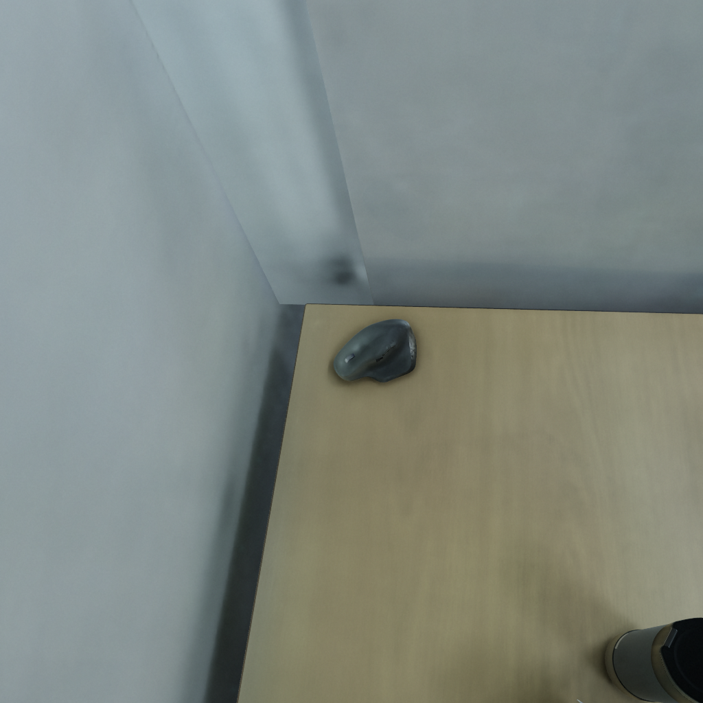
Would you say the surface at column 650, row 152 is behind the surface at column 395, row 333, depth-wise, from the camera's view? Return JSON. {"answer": false}
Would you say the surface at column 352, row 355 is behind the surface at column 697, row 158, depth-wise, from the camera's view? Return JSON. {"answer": true}
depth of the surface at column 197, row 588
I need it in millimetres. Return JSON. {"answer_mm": 782}
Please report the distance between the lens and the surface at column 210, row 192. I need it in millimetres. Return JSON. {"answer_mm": 781}
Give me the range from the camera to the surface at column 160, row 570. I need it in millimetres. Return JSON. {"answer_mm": 685}
